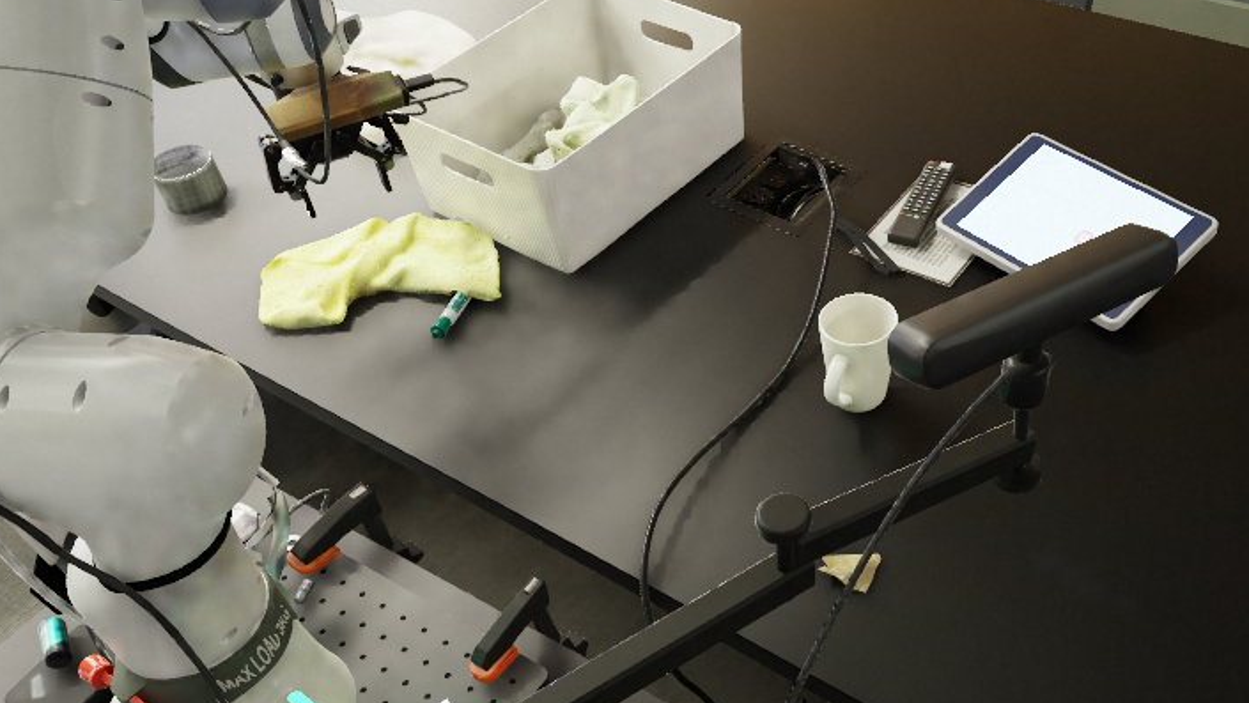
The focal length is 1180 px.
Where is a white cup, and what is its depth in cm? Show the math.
Position in the image: (861, 339)
Opposite edges: (858, 293), (858, 412)
Size in the image = 412 - 293 = 119 px
Real size ~ 12.6 cm
Distance = focal length * real size / size in the image = 1180 * 12.6 / 119 = 124.9 cm
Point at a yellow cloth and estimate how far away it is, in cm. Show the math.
Position in the image: (333, 278)
Opposite edges: (260, 285), (496, 249)
Size in the image = sqrt((496 - 260)**2 + (285 - 249)**2) = 239 px
Real size ~ 30.1 cm
Distance = focal length * real size / size in the image = 1180 * 30.1 / 239 = 148.6 cm
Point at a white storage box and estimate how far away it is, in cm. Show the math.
Position in the image: (585, 38)
Opposite edges: (445, 215), (704, 14)
Size in the image = sqrt((704 - 445)**2 + (215 - 14)**2) = 328 px
Real size ~ 43.3 cm
Distance = focal length * real size / size in the image = 1180 * 43.3 / 328 = 155.8 cm
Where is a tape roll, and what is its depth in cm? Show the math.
Position in the image: (185, 170)
Opposite edges: (172, 147), (204, 210)
Size in the image = sqrt((204 - 172)**2 + (210 - 147)**2) = 71 px
Real size ~ 10.4 cm
Distance = focal length * real size / size in the image = 1180 * 10.4 / 71 = 172.8 cm
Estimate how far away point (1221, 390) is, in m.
1.264
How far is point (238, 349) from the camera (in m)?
1.442
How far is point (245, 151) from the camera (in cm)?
173.8
